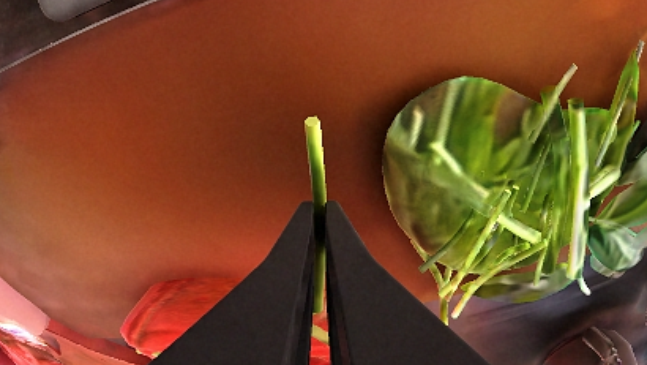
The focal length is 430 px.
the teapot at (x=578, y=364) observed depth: 23 centimetres
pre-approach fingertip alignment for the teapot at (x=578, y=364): right by 19 centimetres / down by 18 centimetres
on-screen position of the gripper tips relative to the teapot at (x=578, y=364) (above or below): above
